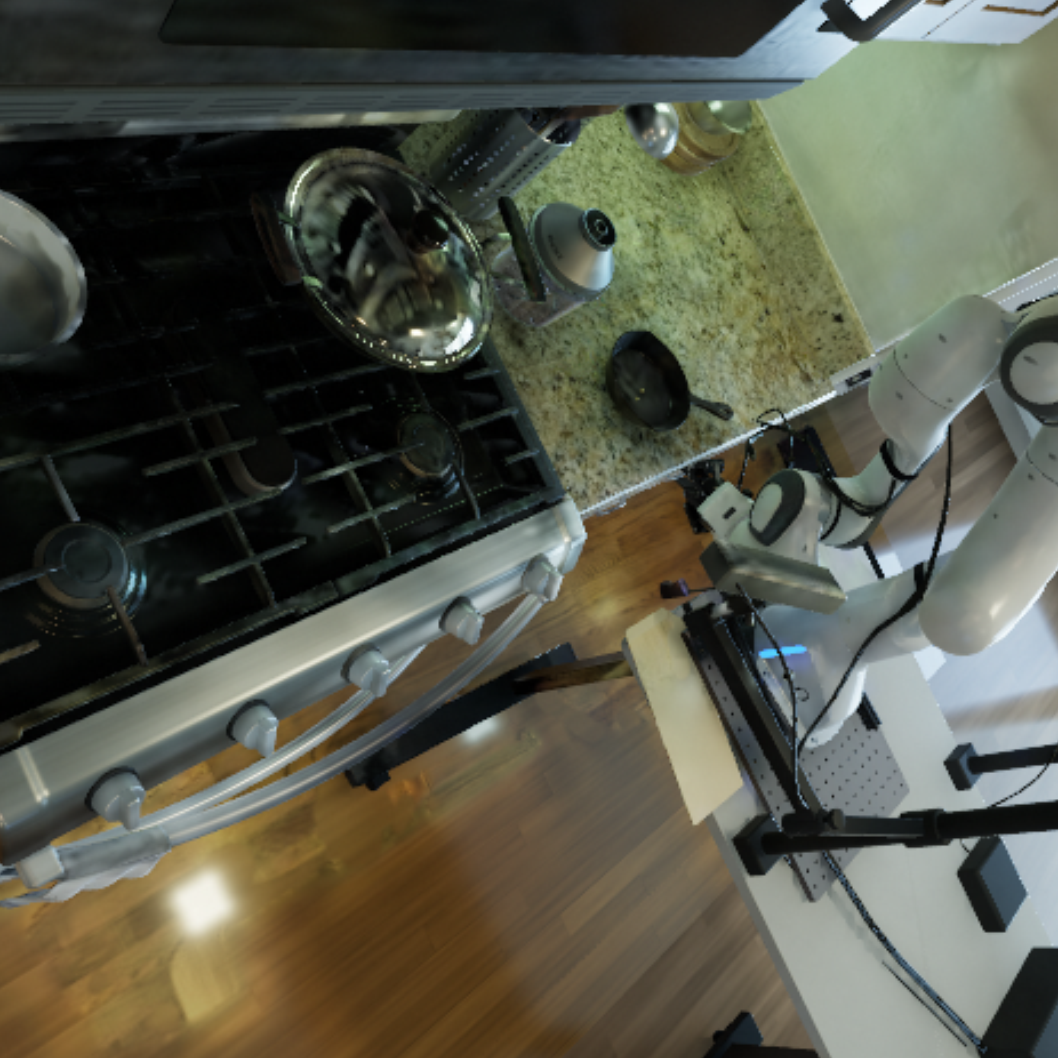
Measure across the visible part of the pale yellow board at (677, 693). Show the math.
Physical size ~ 28.3 cm
Edge pixels: (650, 614), (718, 806)
Size in pixels = sqrt((718 - 650)**2 + (806 - 614)**2) = 204 px
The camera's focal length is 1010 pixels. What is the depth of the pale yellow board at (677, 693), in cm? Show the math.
Distance from the camera = focal length * physical size / size in pixels = 1010 * 28.3 / 204 = 140.1 cm
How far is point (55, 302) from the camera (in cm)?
94.2
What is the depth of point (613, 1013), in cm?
227.1
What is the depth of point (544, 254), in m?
1.273
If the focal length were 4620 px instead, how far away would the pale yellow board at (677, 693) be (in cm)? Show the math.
Distance from the camera = focal length * physical size / size in pixels = 4620 * 28.3 / 204 = 640.9 cm
